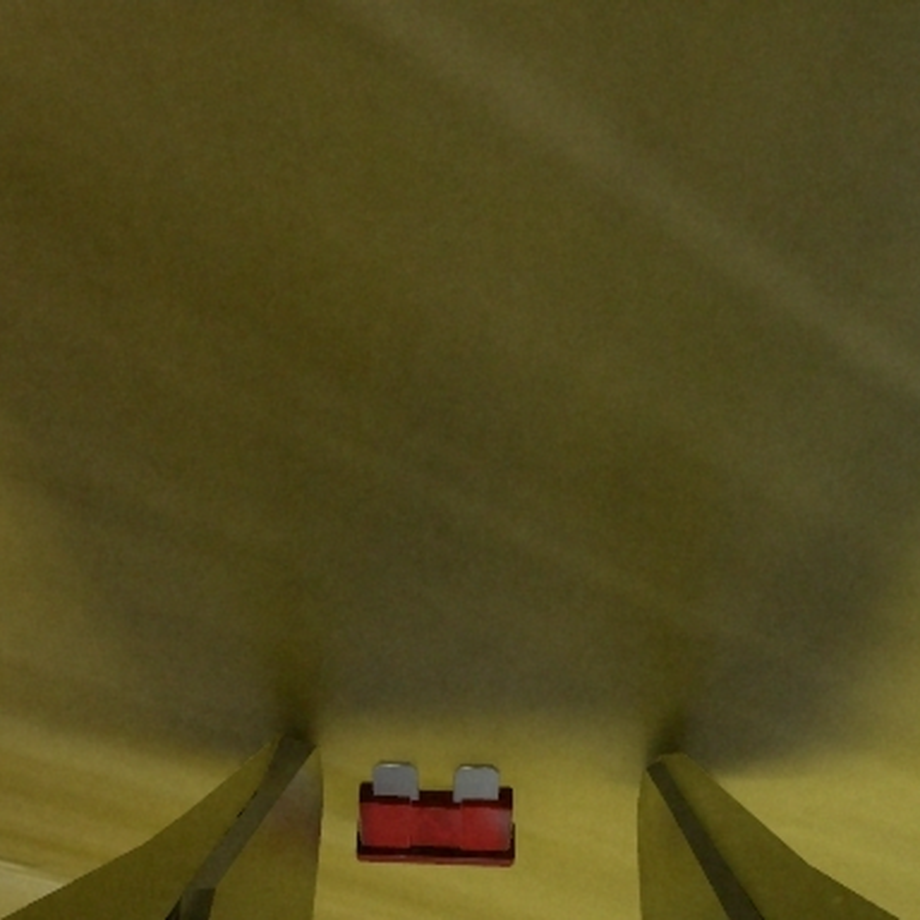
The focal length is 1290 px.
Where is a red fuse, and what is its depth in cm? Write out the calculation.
Location: (427, 839)
Edges: (359, 810), (512, 817)
Span in the image = sqrt((512 - 359)^2 + (817 - 810)^2) = 153 px
Physical span: about 1.8 cm
Depth = focal length * physical span / span in the image = 1290 * 1.8 / 153 = 15.2 cm
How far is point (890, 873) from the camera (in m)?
0.170
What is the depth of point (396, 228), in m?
0.080
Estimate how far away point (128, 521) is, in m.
0.108
